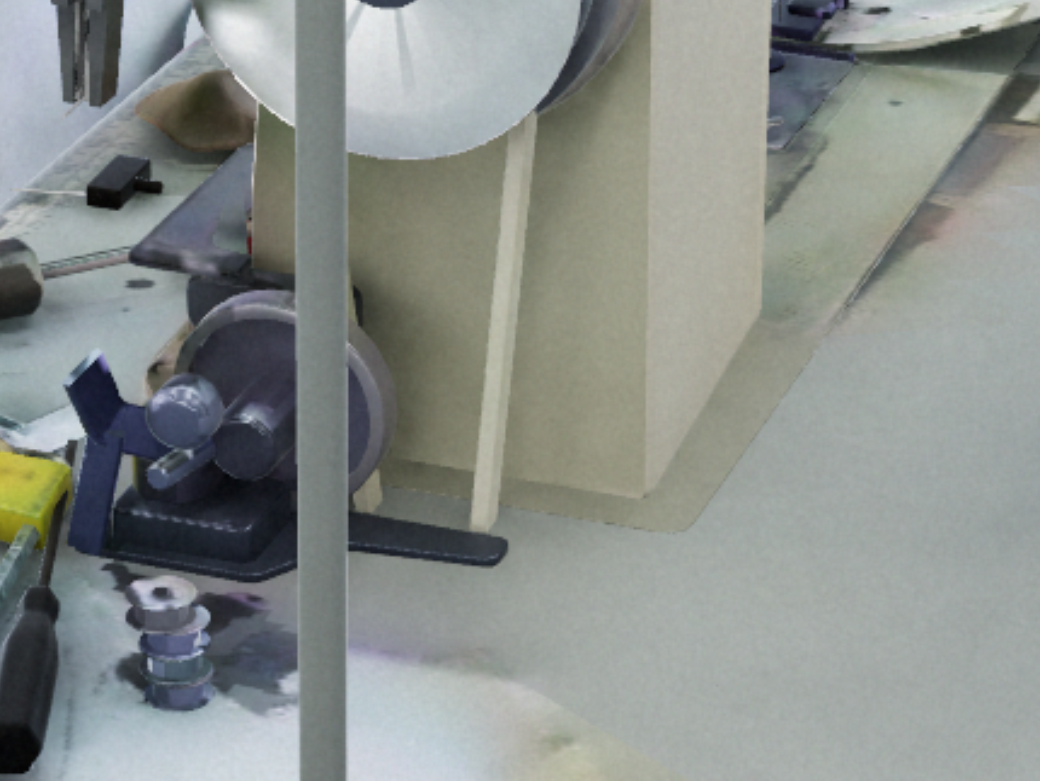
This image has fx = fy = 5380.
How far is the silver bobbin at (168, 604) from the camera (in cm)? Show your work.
True size ≈ 1.8 cm
Edges: (131, 604), (190, 604)
Size in pixels = 190 − 131 = 59 px
Depth = focal length × true size / size in pixels = 5380 × 1.8 / 59 = 164.1 cm
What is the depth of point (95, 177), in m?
1.990
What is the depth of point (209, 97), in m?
2.038
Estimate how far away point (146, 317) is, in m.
1.901
